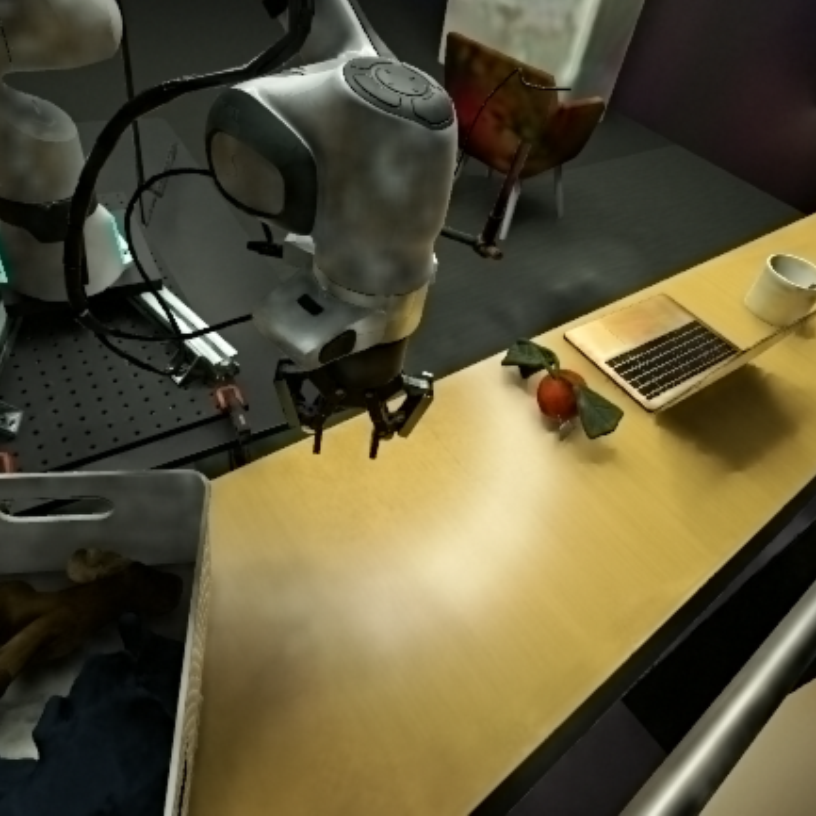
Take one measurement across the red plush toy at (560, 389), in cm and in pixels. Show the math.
True size: about 7.9 cm
Opposite edges: (542, 412), (575, 373)
Size in pixels = sqrt((575 - 542)^2 + (412 - 373)^2) = 51 px
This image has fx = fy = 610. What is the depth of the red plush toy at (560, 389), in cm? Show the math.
Distance from the camera = focal length * true size / size in pixels = 610 * 7.9 / 51 = 94.5 cm
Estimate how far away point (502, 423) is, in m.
0.924
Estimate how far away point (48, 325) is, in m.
0.874
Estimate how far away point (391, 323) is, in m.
0.443
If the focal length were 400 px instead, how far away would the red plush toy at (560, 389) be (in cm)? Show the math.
Distance from the camera = focal length * true size / size in pixels = 400 * 7.9 / 51 = 62.0 cm
